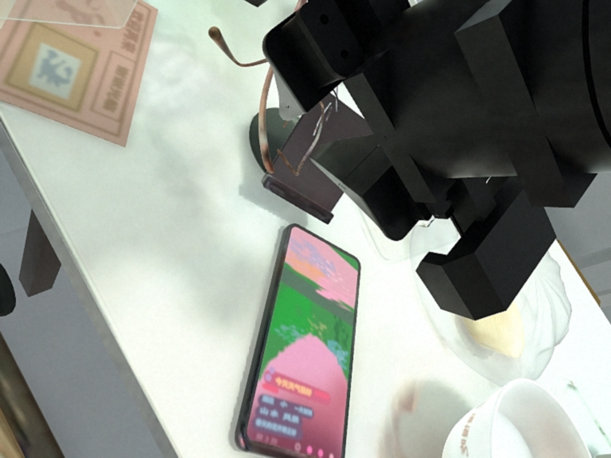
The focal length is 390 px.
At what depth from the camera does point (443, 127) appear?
10.1 cm

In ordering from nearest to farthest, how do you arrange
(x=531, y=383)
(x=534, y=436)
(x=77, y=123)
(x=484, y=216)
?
1. (x=484, y=216)
2. (x=77, y=123)
3. (x=531, y=383)
4. (x=534, y=436)

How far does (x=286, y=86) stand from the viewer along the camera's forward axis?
0.14 meters

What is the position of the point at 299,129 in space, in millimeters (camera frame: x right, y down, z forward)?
(-4, -75, 290)

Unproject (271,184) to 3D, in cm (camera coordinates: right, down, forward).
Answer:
(-2.5, -3.3, 29.0)

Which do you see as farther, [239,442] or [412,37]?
[239,442]

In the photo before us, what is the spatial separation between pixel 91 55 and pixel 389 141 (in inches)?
10.02

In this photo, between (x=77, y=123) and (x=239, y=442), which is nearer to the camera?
(x=239, y=442)

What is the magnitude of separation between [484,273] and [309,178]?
0.590ft

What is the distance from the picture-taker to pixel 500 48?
0.08m

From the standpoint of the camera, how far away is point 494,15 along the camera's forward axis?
0.07 meters

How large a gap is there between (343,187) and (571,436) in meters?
0.30

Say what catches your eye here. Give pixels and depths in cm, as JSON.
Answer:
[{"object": "phone", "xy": [272, 415], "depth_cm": 23.6}, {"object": "wire glasses", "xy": [262, 123], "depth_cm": 19.8}, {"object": "pink card", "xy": [73, 70], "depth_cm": 26.2}]

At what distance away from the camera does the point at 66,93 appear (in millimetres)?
252

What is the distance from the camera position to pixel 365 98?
114mm

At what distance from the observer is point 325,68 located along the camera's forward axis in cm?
12.4

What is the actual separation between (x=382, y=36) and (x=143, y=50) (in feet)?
0.83

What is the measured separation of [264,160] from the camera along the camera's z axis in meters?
0.19
